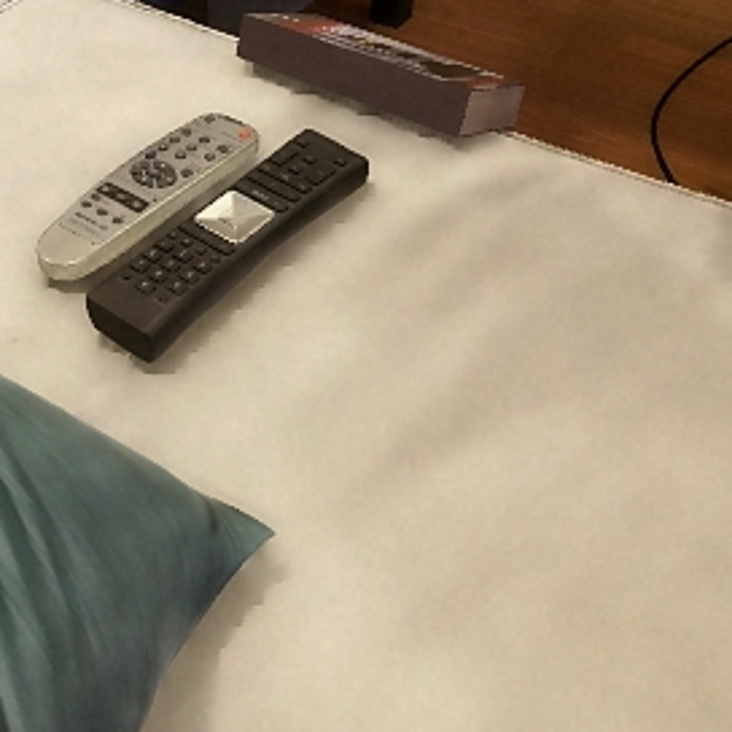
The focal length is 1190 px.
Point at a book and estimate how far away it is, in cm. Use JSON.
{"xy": [396, 68], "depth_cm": 74.4}
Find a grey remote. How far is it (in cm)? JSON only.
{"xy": [149, 173], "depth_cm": 68.5}
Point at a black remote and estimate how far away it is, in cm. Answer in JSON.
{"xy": [305, 187], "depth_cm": 65.7}
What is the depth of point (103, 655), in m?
0.368
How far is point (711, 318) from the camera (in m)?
0.596
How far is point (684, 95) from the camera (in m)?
1.671
